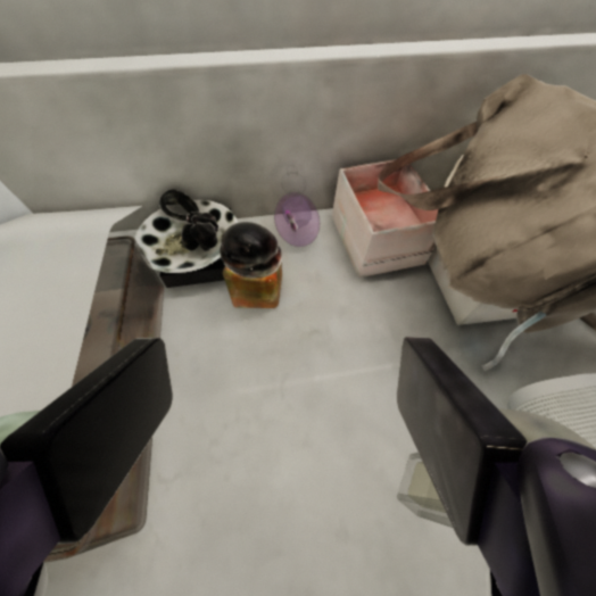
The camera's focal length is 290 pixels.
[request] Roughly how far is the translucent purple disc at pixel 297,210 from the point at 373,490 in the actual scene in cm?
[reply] 25.0 cm.
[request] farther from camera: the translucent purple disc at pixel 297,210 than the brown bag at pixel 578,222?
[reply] Yep.
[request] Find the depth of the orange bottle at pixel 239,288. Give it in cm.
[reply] 25.5 cm.
